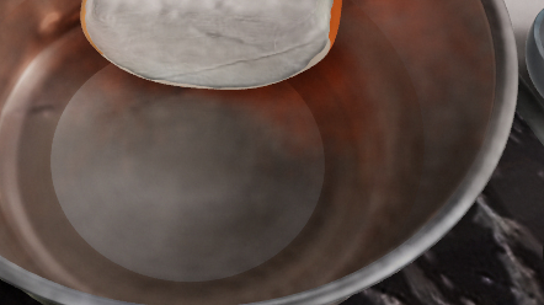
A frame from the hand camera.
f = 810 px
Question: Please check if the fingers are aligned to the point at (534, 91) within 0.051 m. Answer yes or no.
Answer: No

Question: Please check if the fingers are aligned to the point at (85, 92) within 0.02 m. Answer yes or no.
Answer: No

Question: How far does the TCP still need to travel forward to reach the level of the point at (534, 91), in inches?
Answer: That'd be 4.5 in.

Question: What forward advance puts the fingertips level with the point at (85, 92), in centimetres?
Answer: The point at (85, 92) is 10.5 cm ahead.

